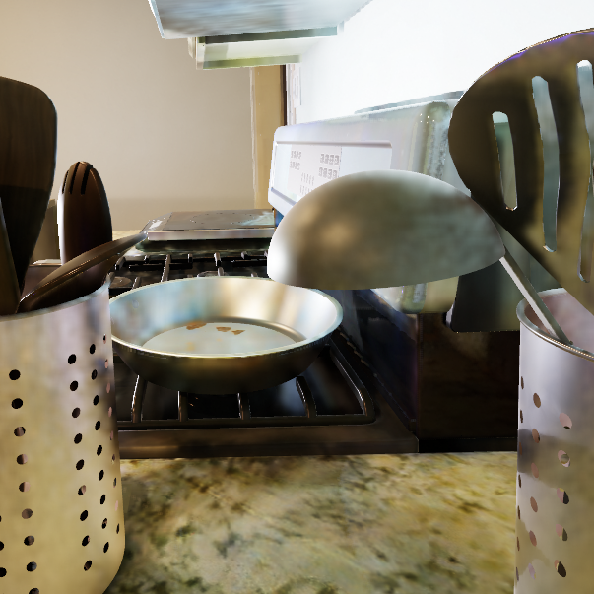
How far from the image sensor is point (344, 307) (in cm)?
67.2

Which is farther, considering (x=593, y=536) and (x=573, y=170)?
(x=593, y=536)

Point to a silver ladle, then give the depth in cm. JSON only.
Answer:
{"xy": [437, 224], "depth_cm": 19.0}

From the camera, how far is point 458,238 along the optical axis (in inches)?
7.51

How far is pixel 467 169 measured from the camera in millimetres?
208

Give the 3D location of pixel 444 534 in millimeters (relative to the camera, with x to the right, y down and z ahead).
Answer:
(84, 144, 400)

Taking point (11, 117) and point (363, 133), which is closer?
point (11, 117)

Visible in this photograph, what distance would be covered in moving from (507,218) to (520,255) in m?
0.254

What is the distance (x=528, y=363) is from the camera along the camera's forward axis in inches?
9.86

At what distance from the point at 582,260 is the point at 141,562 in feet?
1.395

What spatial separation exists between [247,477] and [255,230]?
83.9 centimetres

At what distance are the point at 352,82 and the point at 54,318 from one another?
0.945 metres

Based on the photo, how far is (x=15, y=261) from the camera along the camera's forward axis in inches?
8.99

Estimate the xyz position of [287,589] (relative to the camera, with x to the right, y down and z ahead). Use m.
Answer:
(-0.014, 0.162, 0.342)

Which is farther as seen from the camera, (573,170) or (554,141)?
(554,141)

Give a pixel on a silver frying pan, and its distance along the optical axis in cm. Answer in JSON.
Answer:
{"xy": [253, 336], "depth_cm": 64.0}

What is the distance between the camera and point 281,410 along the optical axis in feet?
1.899

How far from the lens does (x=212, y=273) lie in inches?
40.31

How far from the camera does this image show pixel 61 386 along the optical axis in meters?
0.262
